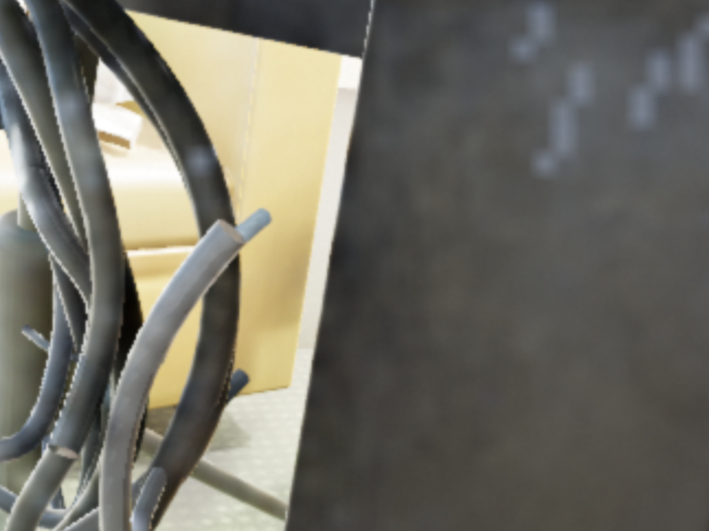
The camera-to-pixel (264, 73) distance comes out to 1034mm.
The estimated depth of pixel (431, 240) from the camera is 157mm.
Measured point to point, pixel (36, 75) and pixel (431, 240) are 74mm apart.
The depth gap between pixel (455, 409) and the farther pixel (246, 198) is 925mm.
